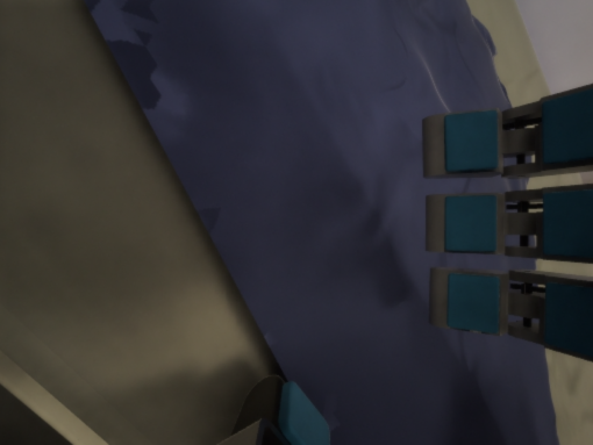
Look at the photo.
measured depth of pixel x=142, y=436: 10 cm
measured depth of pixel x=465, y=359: 20 cm
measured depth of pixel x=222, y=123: 12 cm
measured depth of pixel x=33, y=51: 9 cm
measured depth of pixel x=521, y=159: 14 cm
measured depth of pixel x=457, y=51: 33 cm
